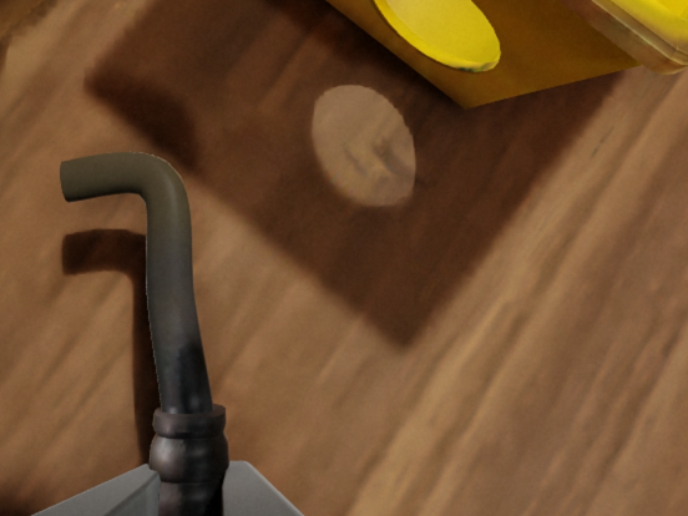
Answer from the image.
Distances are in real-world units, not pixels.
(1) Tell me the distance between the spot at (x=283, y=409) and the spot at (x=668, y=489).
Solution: I get 0.066 meters.
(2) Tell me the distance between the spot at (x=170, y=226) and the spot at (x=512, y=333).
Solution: I get 0.062 meters.
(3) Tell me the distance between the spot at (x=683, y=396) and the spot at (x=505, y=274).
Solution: I get 0.036 meters.
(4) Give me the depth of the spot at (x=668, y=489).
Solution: The depth is 0.101 meters.
